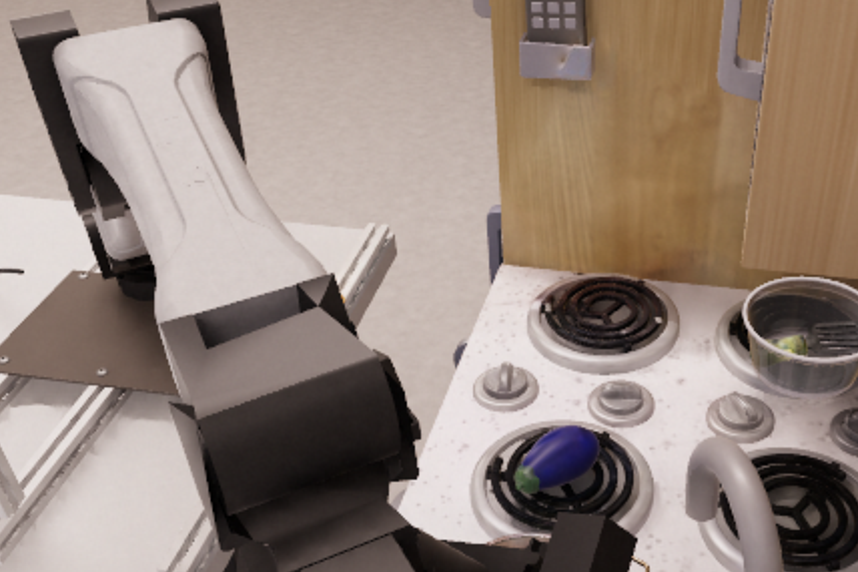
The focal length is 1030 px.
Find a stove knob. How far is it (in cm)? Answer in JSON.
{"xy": [856, 426], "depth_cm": 79.4}
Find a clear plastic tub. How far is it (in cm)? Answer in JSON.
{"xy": [792, 316], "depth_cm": 86.0}
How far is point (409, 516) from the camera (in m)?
0.742
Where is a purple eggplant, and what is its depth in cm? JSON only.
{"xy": [582, 450], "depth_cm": 72.4}
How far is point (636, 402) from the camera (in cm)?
81.7
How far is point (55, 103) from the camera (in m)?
0.483
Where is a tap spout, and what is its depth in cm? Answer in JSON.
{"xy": [764, 548], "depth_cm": 47.6}
